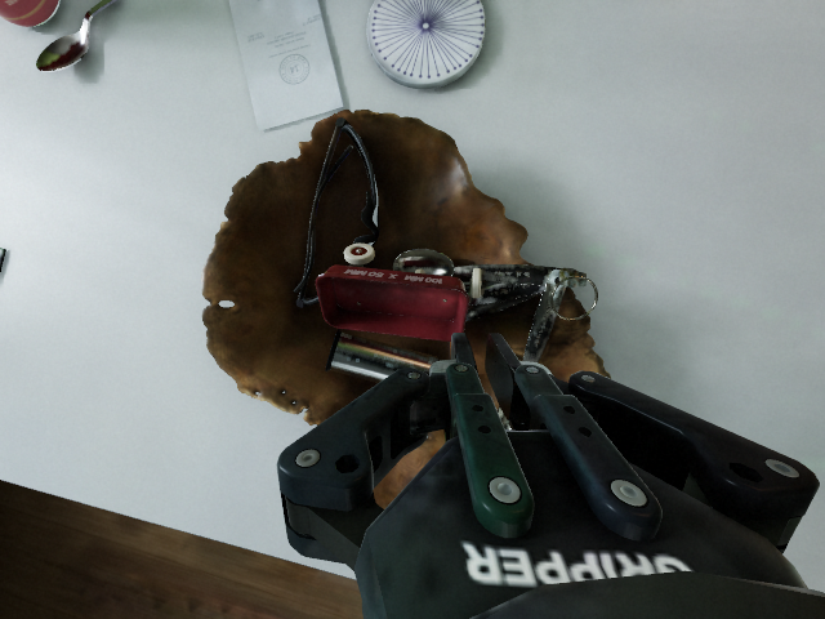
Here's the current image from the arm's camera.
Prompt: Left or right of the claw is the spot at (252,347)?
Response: Left

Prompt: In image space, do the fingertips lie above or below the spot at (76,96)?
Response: Below

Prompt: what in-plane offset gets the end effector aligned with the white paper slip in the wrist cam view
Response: Left by 0.143 m; up by 0.202 m

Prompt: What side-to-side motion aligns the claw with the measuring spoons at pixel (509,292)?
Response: Right by 0.036 m

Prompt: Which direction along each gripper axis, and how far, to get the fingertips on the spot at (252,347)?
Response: Left by 0.153 m; down by 0.029 m; forward by 0.061 m

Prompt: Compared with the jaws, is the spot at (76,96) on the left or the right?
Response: Left

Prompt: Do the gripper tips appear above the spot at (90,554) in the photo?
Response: Yes

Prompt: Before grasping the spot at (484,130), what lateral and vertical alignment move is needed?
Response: Right by 0.027 m; up by 0.133 m

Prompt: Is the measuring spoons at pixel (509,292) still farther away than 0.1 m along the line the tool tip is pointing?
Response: No

